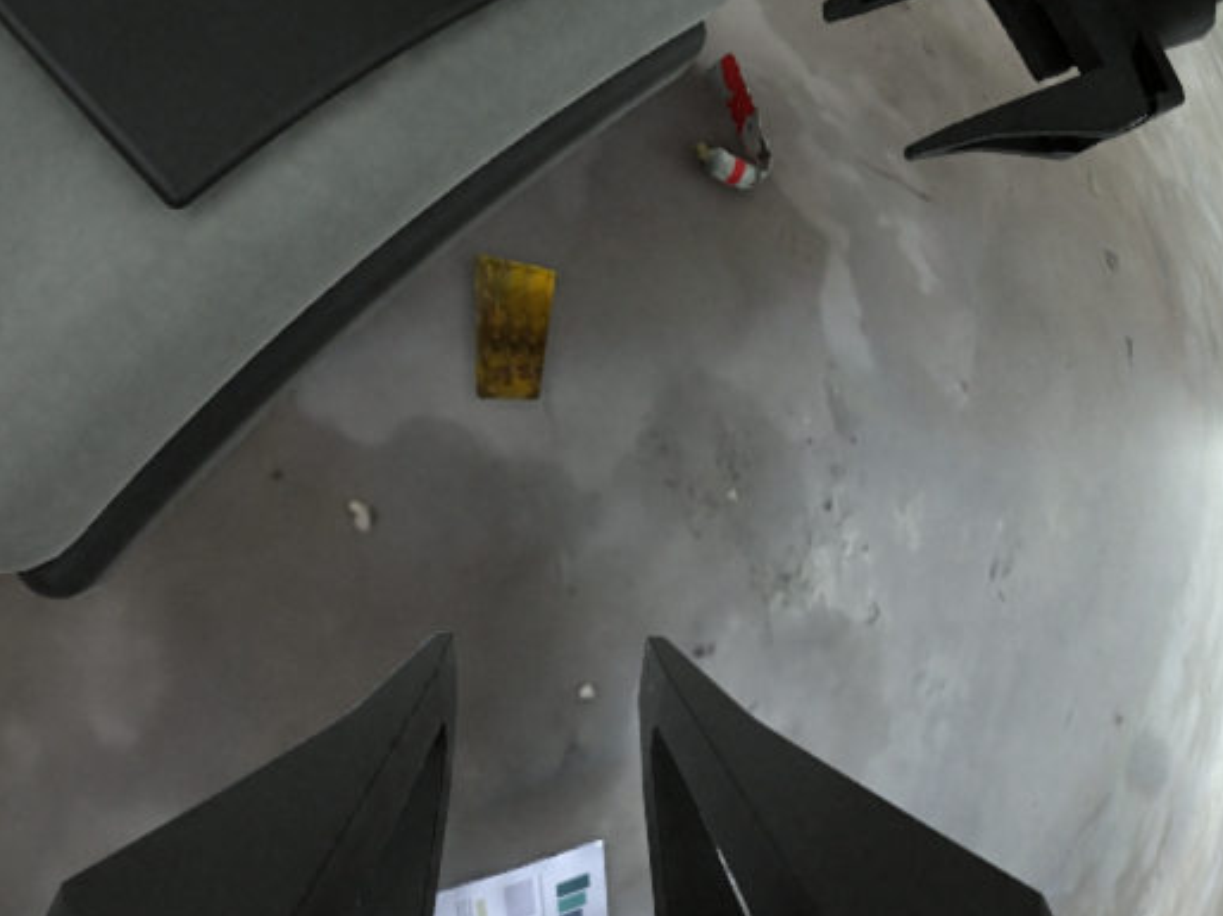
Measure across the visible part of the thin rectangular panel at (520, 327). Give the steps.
True size ~ 4.5 cm
Opposite edges: (476, 327), (549, 327)
Size in pixels = 549 - 476 = 73 px
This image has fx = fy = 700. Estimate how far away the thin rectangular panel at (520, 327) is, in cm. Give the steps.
Distance from the camera = focal length * true size / size in pixels = 700 * 4.5 / 73 = 43.2 cm
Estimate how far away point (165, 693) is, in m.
0.34
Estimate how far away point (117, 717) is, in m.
0.33
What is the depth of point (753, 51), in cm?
48.1
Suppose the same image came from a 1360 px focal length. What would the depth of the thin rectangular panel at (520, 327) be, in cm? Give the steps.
Distance from the camera = focal length * true size / size in pixels = 1360 * 4.5 / 73 = 83.8 cm
